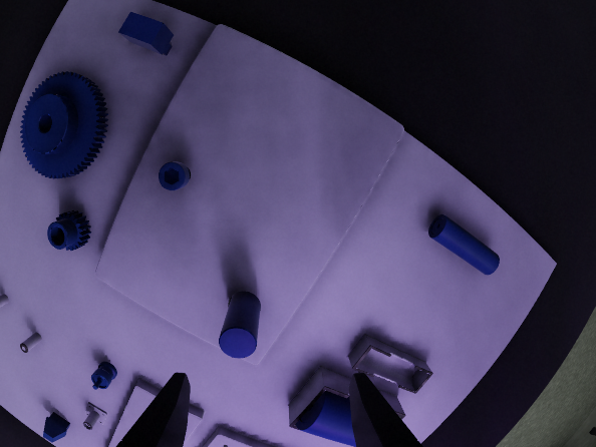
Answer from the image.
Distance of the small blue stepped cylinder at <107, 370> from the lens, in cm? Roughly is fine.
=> Approximately 17 centimeters.
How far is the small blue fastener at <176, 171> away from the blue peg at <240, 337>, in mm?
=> approx 77 millimeters
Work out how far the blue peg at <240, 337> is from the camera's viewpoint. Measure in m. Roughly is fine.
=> Close to 0.12 meters.
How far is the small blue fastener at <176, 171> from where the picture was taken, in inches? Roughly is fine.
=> It's roughly 5 inches from the lens.
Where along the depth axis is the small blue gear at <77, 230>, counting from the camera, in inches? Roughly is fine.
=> It's roughly 6 inches from the lens.
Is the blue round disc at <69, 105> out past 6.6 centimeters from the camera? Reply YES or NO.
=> YES
